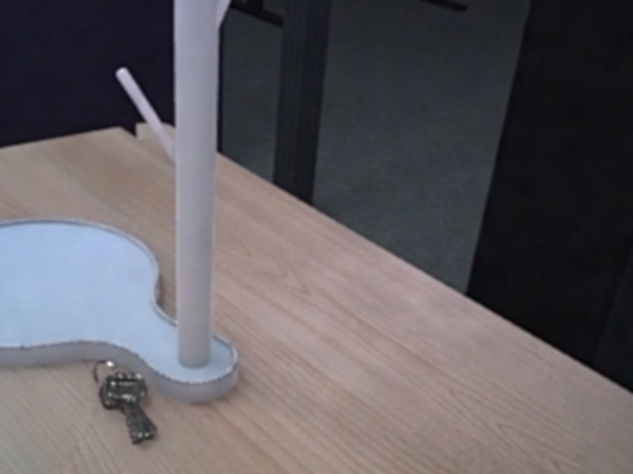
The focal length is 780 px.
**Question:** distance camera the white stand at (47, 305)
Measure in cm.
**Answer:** 51.1 cm

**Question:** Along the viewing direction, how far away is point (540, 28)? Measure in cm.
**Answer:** 65.5 cm

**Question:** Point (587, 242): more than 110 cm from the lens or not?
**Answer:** no

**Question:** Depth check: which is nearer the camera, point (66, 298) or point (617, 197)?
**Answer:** point (66, 298)

